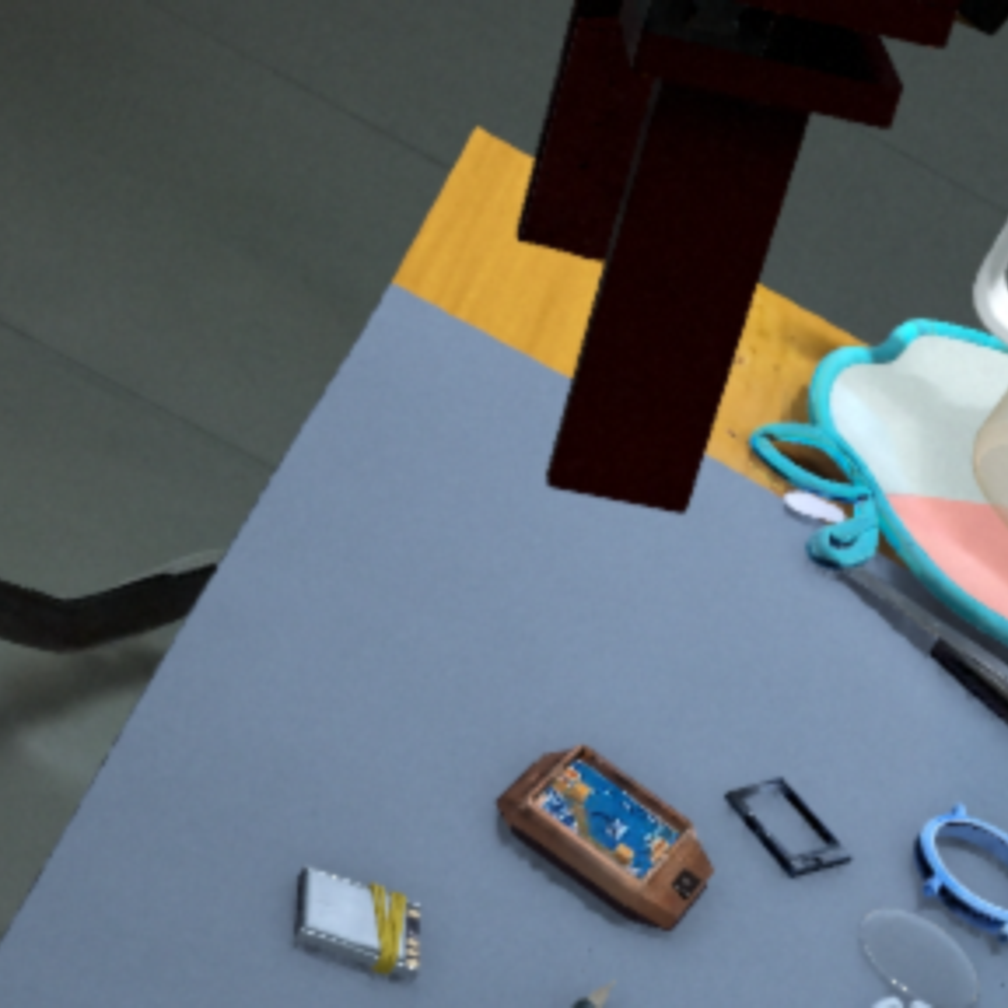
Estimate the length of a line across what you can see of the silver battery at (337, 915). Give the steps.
Physical size ≈ 2.0 cm
Opposite edges: (298, 902), (377, 928)
Apparent size = √((377 - 298)² + (928 - 902)²) = 83 px
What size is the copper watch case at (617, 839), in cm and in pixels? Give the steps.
Physical size ≈ 5.6 cm
Opposite edges: (525, 772), (698, 899)
Apparent size = √((698 - 525)² + (899 - 772)²) = 215 px
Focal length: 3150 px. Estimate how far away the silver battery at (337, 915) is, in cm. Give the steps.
Depth = focal length × physical size / apparent size = 3150 × 2.0 / 83 = 75.9 cm
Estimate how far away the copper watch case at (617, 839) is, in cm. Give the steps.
Depth = focal length × physical size / apparent size = 3150 × 5.6 / 215 = 82.0 cm
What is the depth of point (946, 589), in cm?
99.4
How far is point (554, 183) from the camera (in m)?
0.568
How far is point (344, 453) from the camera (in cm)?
91.0
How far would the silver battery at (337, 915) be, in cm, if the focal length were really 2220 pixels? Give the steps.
Depth = focal length × physical size / apparent size = 2220 × 2.0 / 83 = 53.5 cm
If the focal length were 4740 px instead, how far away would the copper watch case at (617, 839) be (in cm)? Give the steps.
Depth = focal length × physical size / apparent size = 4740 × 5.6 / 215 = 123.5 cm
